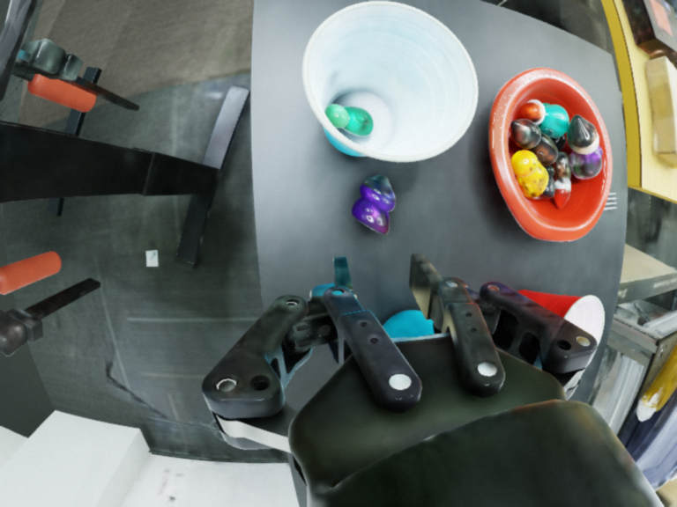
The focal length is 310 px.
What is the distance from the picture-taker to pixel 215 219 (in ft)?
3.120

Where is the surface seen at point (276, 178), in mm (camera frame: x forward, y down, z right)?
(255, -65, -53)

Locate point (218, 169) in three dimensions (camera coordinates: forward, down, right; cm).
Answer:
(86.8, -25.7, -36.8)

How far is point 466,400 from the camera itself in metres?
0.073

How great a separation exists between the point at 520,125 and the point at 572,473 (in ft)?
0.922

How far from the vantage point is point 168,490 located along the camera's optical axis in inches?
34.90

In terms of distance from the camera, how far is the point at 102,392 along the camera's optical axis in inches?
40.19

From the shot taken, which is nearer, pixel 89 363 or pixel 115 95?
pixel 115 95

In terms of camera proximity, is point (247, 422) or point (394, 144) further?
point (394, 144)

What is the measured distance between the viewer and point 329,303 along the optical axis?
0.118 meters

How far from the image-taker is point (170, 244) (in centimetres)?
94.8

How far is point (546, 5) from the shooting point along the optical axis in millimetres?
894

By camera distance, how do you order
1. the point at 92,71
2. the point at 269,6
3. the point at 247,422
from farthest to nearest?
the point at 92,71 > the point at 269,6 > the point at 247,422

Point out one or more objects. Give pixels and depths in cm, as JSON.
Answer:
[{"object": "purple toy", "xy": [378, 193], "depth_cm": 24.4}, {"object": "blue cup", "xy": [372, 76], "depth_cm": 21.7}, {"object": "small green toy", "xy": [344, 118], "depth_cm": 21.9}, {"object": "small toys", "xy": [578, 140], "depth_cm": 21.6}, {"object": "black figurine", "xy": [529, 129], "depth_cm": 22.5}]

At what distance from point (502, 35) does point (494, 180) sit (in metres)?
0.174

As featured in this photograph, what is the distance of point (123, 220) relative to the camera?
91.2 cm

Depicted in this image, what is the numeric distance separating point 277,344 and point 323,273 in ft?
0.572

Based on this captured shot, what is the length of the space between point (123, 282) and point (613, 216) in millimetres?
1358
